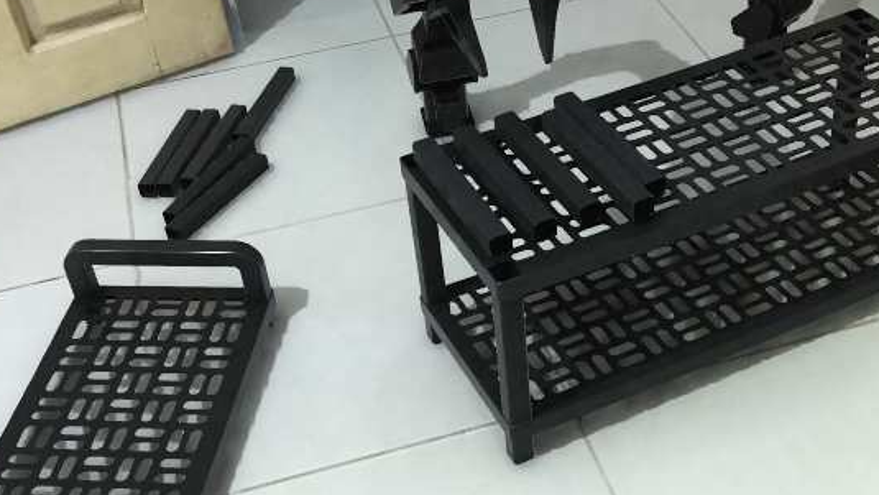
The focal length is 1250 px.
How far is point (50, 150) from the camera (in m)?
1.666
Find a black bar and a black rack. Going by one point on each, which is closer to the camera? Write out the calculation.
Black bar: pixel (252, 125), depth: about 164.5 cm
Black rack: pixel (848, 160), depth: about 116.8 cm
Depths: 116.8 < 164.5
Closer to the camera: black rack
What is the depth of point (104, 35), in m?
1.708
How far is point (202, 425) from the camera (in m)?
1.212
